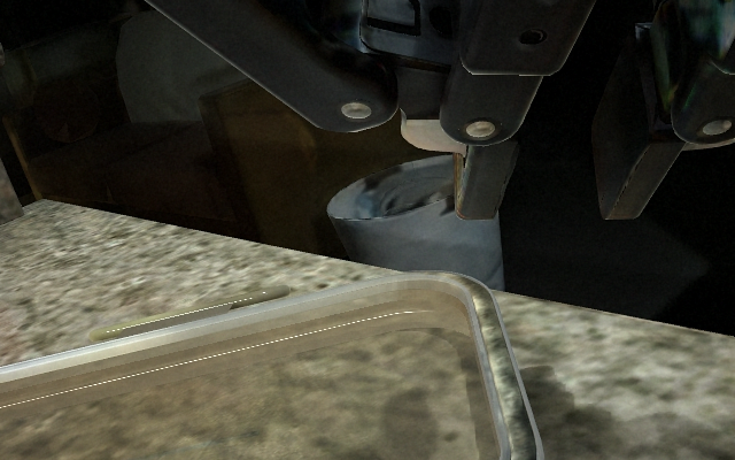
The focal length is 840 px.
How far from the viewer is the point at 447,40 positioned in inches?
4.71

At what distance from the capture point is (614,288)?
2029 millimetres

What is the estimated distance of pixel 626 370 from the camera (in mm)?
192

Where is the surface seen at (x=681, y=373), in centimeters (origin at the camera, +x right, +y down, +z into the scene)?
(6.9, 3.1, 18.6)

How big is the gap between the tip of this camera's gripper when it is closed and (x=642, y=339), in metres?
0.057

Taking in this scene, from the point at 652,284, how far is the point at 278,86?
2.011 metres

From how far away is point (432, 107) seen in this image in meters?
0.130

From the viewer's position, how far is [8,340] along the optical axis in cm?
31.2

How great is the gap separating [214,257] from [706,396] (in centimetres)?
21.2

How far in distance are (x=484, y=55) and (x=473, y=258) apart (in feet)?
6.308

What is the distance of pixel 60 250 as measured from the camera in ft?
1.340

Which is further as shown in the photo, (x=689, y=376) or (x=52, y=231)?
(x=52, y=231)

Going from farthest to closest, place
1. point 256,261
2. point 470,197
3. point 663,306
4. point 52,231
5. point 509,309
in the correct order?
point 663,306 > point 52,231 > point 256,261 > point 509,309 > point 470,197

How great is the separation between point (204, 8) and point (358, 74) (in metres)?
0.023

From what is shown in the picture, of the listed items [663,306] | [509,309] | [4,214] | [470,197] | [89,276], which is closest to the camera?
[470,197]

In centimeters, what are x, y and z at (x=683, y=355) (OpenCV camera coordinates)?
(7.2, 2.9, 19.1)

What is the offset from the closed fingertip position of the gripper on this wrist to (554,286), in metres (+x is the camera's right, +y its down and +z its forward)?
(0.433, 0.154, 1.946)

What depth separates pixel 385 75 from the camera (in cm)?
11.6

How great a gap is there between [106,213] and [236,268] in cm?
16.1

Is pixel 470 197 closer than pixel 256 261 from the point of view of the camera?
Yes

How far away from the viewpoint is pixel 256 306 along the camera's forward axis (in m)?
0.240

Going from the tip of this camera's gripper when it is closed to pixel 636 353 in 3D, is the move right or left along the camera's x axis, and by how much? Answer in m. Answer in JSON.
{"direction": "right", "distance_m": 0.028}

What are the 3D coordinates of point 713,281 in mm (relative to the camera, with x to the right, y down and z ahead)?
(795, 117, 1938)

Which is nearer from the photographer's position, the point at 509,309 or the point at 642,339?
the point at 642,339

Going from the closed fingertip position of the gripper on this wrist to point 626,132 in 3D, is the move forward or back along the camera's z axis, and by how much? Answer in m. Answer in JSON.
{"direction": "back", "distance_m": 0.026}

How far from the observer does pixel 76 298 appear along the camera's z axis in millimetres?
337

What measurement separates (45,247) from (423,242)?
155.0 centimetres
